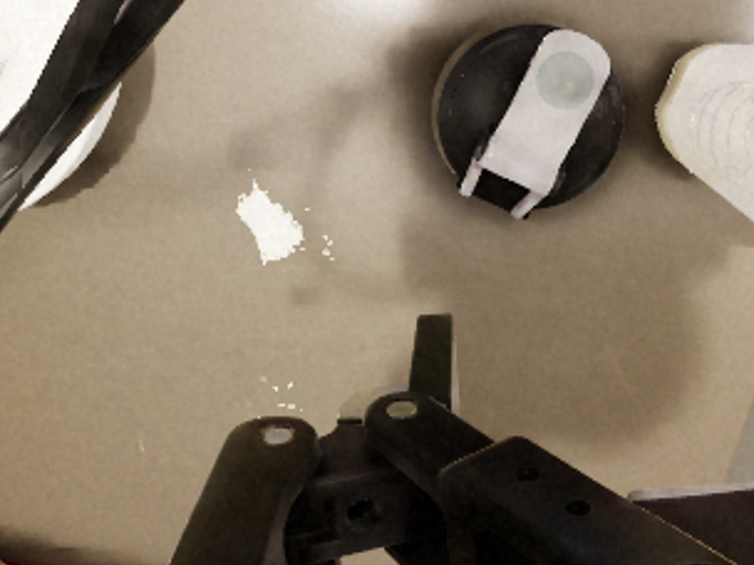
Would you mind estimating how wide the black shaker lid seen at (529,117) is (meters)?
about 0.093m
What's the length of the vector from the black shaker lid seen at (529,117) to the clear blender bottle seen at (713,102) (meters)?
about 0.082m
